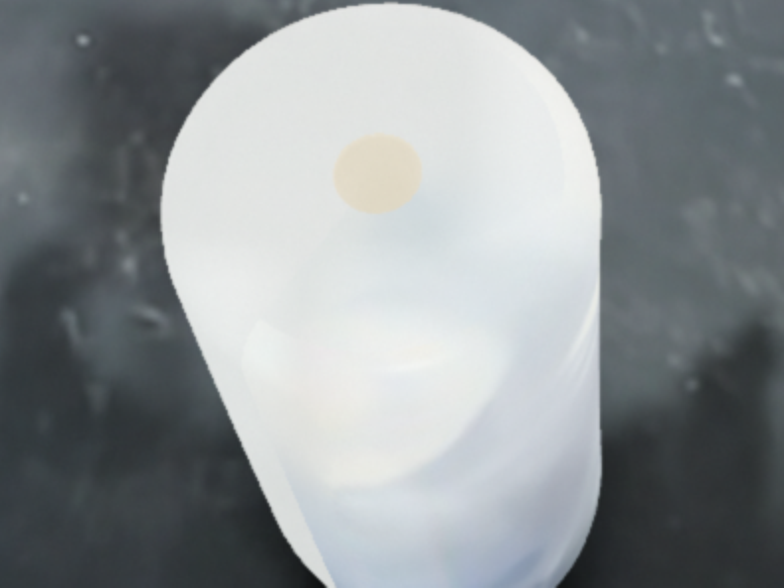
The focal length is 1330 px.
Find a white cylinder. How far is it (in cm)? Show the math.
Location: (442, 187)
Endpoints: (178, 295), (599, 295)
Apparent span = 599 - 178 = 421 px
Real span ≈ 5.5 cm
Depth = focal length × real span / apparent span = 1330 × 5.5 / 421 = 17.4 cm
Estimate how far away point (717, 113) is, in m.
0.271
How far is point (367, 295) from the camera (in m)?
0.168
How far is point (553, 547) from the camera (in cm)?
21.4
